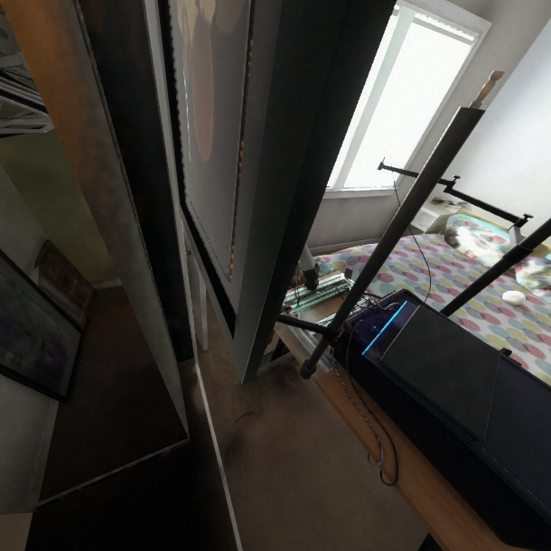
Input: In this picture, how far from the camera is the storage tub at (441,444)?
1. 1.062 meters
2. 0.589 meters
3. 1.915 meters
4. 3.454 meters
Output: 2
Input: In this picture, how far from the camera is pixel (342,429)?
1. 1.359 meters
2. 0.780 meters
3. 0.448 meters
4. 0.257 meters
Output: 1
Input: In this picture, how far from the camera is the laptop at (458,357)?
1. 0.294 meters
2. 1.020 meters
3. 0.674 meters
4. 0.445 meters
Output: 3
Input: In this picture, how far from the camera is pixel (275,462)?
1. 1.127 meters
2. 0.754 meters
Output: 1
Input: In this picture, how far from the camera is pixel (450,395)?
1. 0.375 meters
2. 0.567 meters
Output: 2
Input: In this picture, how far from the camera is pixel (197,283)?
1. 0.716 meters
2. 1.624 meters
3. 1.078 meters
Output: 3
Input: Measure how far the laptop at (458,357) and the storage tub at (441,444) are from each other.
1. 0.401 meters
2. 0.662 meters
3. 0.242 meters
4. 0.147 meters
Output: 3
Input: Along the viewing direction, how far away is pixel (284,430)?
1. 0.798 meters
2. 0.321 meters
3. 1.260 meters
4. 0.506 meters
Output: 3
